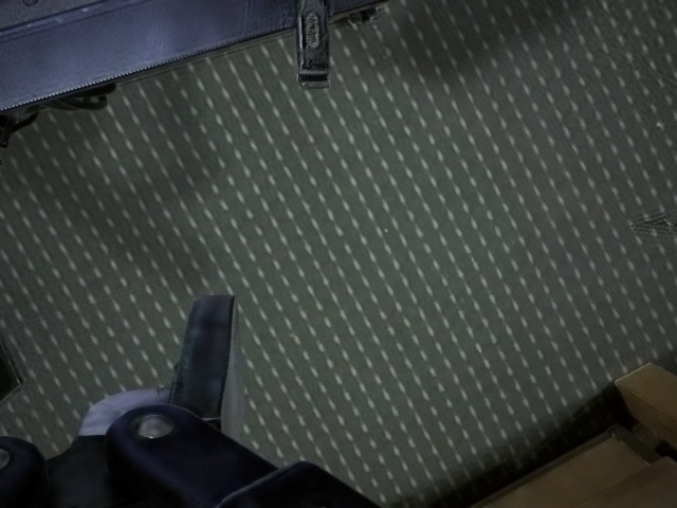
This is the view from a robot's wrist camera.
how far is point (x=109, y=56) off the gripper centerline, left or right in m? Number only. Count right as positive.
-0.149

Moving forward 0.55 metres along where it's aimed, does the hand stay short of point (x=109, y=56)?
no

